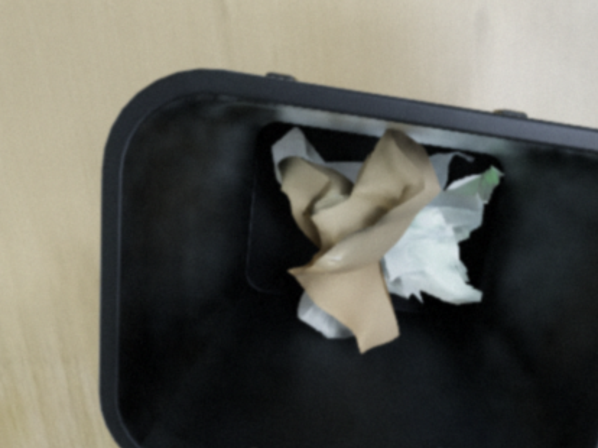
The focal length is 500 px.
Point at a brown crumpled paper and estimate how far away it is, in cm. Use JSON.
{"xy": [360, 239], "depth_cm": 23.1}
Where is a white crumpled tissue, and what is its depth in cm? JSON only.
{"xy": [429, 256], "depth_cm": 27.0}
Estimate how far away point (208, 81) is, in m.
0.150
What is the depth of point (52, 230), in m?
0.327
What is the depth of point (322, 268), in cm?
24.3
